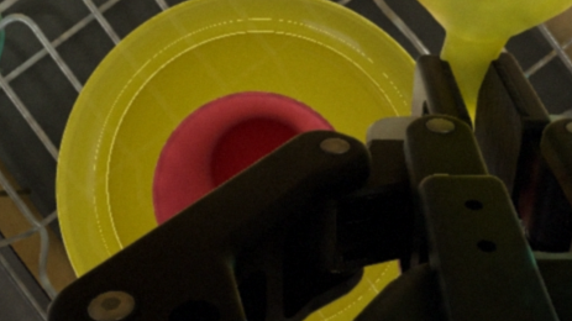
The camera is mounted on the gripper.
- Which of the point at (x=297, y=251) and the point at (x=389, y=315) is the camera farther from?
- the point at (x=297, y=251)
- Which of the point at (x=200, y=135) and the point at (x=262, y=317) is the camera farther from?
- the point at (x=200, y=135)
- Which of the point at (x=410, y=141) and the point at (x=231, y=275) is the camera farther from?
- the point at (x=410, y=141)
- Let me know the depth of the point at (x=392, y=200).
- 12 cm
- How long would a straight line from the point at (x=392, y=200) to the point at (x=200, y=135) be?
- 20 cm
- How long would a straight line from the point at (x=389, y=315) to the point at (x=262, y=317) be?
- 3 cm
- Not the pixel distance, the real one: how far is the point at (x=410, y=141) from the point at (x=231, y=275)?
- 4 cm
